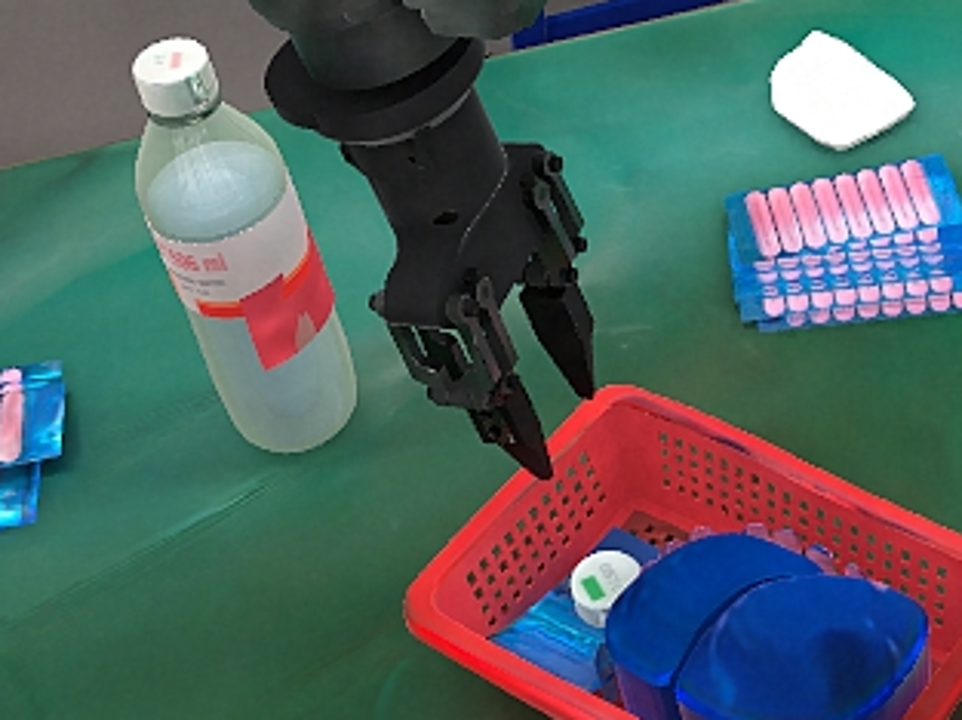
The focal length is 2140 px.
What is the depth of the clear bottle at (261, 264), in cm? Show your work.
Physical size ≈ 6.6 cm
Edges: (179, 298), (316, 243)
Apparent size = sqrt((316 - 179)^2 + (298 - 243)^2) = 148 px
Depth = focal length * physical size / apparent size = 2140 * 6.6 / 148 = 95.4 cm
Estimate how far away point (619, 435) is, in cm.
96.4
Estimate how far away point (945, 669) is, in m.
0.83
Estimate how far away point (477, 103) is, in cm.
75.2
